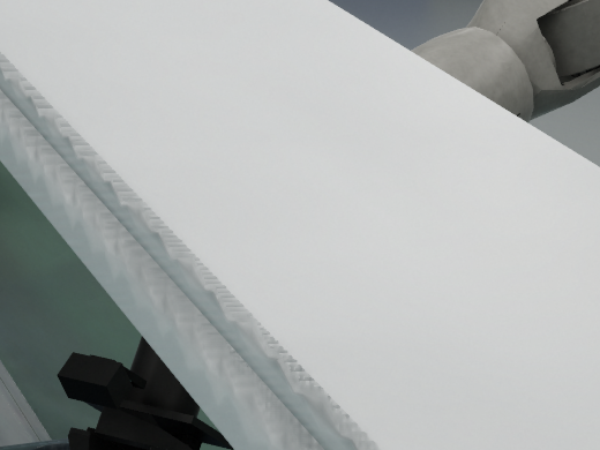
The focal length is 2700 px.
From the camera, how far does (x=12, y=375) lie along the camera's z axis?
2.56 m

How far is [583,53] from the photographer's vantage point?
2.17 m

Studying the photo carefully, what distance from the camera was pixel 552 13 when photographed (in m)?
2.16

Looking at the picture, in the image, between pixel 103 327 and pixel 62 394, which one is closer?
pixel 62 394

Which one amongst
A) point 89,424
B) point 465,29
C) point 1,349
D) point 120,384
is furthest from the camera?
point 1,349

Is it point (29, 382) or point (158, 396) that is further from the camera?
point (29, 382)

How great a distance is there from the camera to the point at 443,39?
6.919ft

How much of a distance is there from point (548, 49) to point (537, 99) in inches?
1.79

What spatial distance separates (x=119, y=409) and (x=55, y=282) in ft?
3.16

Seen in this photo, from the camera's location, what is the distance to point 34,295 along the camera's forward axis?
2816 mm

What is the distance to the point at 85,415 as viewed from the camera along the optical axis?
8.077 feet

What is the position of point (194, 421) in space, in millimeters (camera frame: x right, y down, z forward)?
(-74, 138, 1890)

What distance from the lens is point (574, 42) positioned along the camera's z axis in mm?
2165

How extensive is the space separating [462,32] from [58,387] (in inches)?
24.62

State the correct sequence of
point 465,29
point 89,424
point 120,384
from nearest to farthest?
1. point 120,384
2. point 465,29
3. point 89,424

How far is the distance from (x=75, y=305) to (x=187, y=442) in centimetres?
87.2

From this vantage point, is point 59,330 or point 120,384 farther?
point 59,330

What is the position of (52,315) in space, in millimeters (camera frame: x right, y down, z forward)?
(-253, 93, 2753)

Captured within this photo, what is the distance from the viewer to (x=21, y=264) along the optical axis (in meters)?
2.92

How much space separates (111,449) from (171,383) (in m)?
0.07

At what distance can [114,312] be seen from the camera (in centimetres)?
278.0

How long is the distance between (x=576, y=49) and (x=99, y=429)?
0.53 meters

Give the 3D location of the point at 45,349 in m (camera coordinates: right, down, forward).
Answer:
(-0.250, 0.122, 2.645)
